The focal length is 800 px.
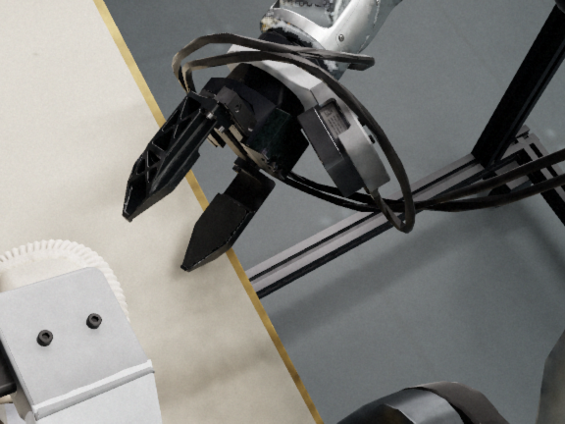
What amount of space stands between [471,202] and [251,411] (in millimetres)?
179

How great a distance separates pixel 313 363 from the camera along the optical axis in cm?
132.7

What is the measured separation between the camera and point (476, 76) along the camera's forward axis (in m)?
1.72

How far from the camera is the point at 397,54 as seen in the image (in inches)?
67.94

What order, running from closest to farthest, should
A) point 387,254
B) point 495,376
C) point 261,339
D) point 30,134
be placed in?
point 261,339 < point 30,134 < point 495,376 < point 387,254

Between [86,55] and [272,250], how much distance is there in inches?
33.76

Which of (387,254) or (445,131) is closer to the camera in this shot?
(387,254)

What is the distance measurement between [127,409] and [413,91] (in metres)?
1.45

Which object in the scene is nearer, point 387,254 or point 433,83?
point 387,254

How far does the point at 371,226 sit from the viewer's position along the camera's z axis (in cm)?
132.7

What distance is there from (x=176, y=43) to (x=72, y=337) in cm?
141.7

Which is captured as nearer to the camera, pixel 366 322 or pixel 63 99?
pixel 63 99

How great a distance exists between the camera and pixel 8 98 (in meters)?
0.57

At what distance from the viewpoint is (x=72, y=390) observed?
0.29 meters

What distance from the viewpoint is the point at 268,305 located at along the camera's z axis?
4.498 ft

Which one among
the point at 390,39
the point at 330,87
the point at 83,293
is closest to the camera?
the point at 83,293

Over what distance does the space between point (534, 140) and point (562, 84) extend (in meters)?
0.34

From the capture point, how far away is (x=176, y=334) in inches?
19.48

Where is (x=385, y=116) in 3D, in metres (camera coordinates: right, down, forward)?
(0.210, -0.194, 1.630)

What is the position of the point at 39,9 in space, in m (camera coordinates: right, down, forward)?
(-0.187, -0.156, 0.619)

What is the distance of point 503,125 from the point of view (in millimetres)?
1334

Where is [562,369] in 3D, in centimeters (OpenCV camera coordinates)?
(13.0, 7.3, 37.5)

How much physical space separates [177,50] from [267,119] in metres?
1.24
